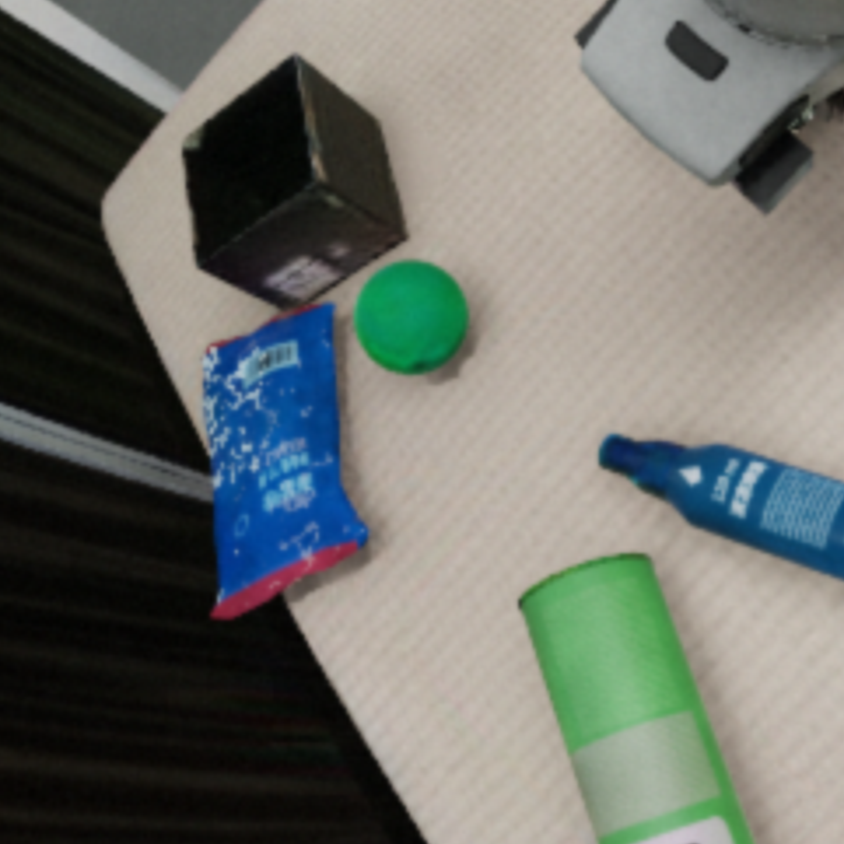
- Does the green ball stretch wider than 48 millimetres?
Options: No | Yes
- Yes
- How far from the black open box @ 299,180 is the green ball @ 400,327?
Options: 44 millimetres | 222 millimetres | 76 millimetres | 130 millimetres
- 222 millimetres
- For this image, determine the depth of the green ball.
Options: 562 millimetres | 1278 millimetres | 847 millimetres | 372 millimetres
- 562 millimetres
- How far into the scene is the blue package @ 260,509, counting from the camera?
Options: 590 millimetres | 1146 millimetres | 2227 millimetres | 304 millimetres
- 590 millimetres
